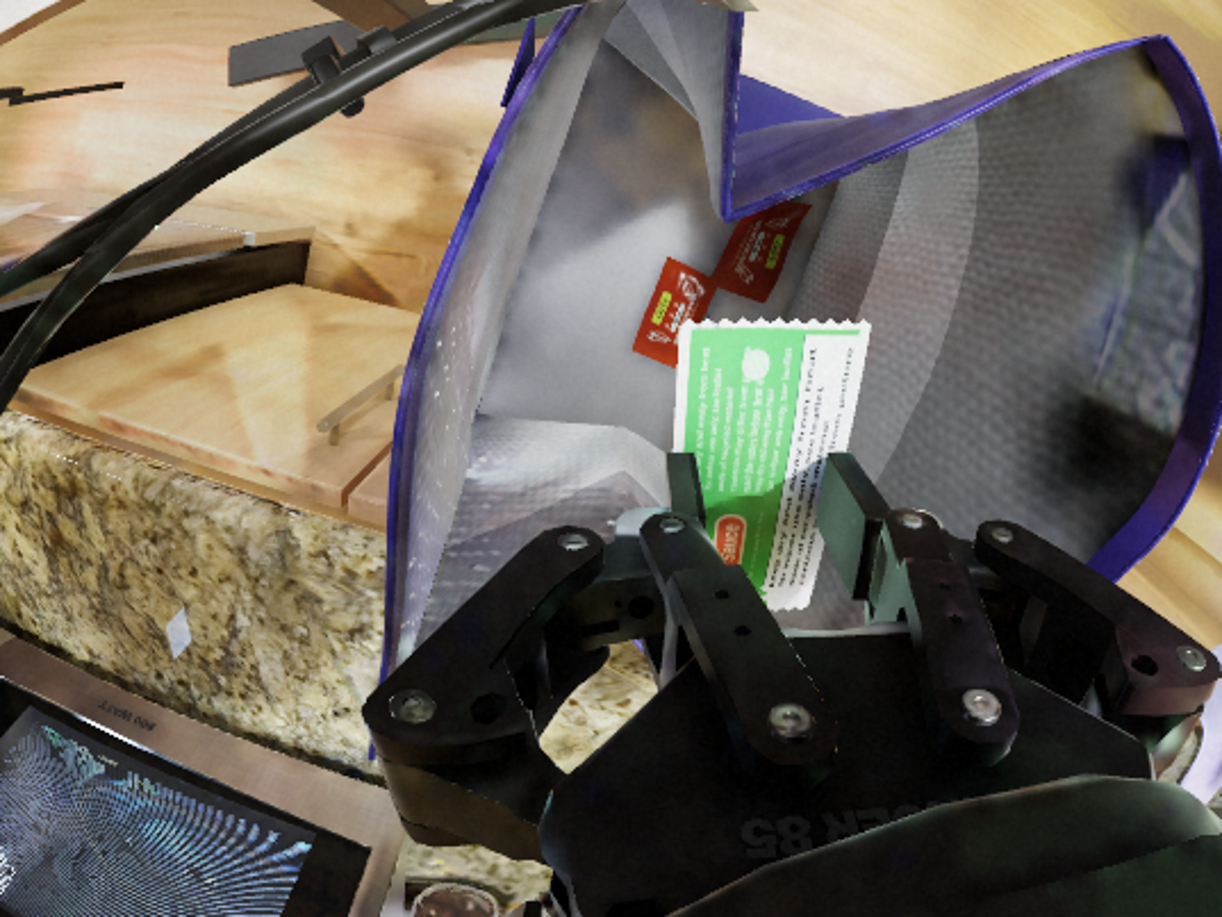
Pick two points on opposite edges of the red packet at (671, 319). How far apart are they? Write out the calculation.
Actual span ≈ 7.9 cm
Edge pixels: (655, 361), (693, 268)
Span in the image = √((693 - 655)² + (361 - 268)²) = 100 px
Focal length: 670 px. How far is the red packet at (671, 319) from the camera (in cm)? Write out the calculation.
Distance from the camera = focal length × actual span / span in the image = 670 × 7.9 / 100 = 52.9 cm
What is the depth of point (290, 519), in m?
0.384
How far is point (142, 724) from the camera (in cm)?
38.8
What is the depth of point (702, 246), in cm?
48.6
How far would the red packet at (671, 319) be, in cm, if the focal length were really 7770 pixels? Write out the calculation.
Distance from the camera = focal length × actual span / span in the image = 7770 × 7.9 / 100 = 613.8 cm
